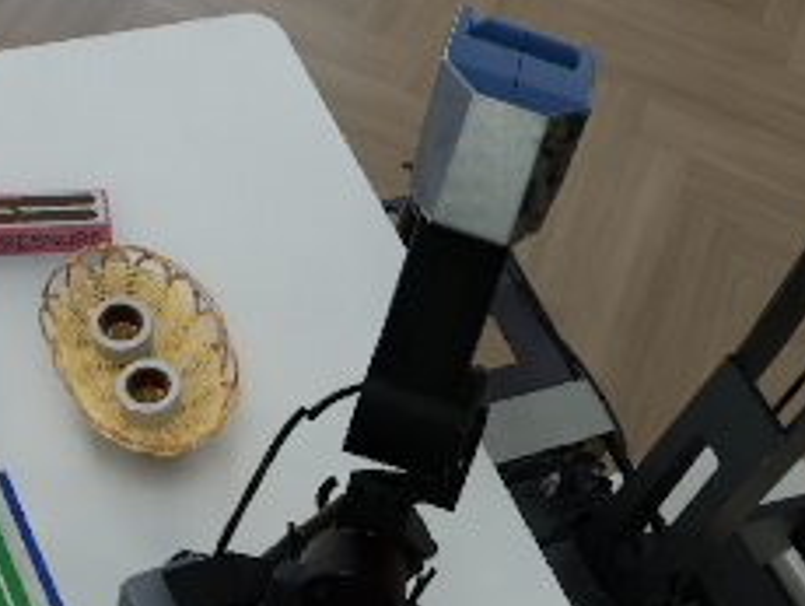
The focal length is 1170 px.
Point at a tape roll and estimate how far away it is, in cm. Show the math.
Pixel: (148, 415)
Endpoints: (115, 394), (182, 394)
Apparent size = 182 − 115 = 67 px
Actual size ≈ 4.6 cm
Distance = focal length × actual size ÷ apparent size = 1170 × 4.6 ÷ 67 = 80.3 cm
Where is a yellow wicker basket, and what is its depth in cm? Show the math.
Pixel: (85, 373)
Endpoints: (64, 385), (218, 308)
Apparent size = √((218 − 64)² + (385 − 308)²) = 172 px
Actual size ≈ 12.1 cm
Distance = focal length × actual size ÷ apparent size = 1170 × 12.1 ÷ 172 = 82.3 cm
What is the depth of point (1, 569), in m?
0.607
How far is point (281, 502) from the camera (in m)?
0.825
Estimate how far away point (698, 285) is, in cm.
203.4
